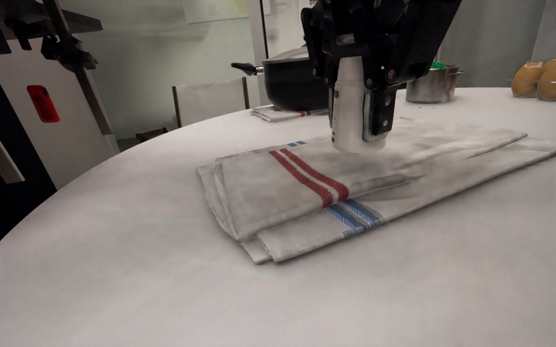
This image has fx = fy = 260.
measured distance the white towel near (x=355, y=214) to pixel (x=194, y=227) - 0.13 m
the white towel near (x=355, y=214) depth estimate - 0.19 m
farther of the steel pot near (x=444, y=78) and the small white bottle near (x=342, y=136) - The steel pot
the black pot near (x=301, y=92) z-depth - 0.52 m
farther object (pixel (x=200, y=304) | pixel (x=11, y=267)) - Pixel (x=11, y=267)
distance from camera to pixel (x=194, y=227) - 0.21 m
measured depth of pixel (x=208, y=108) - 1.55 m
